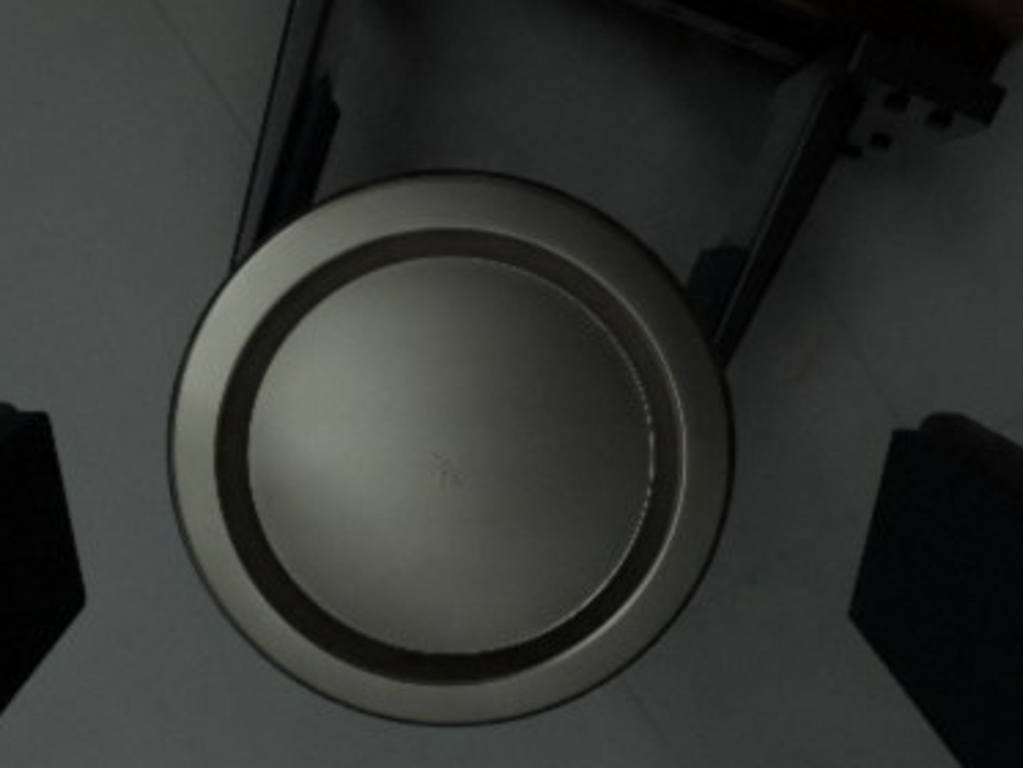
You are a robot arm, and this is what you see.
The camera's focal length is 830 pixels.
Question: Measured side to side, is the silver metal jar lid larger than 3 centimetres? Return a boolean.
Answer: True

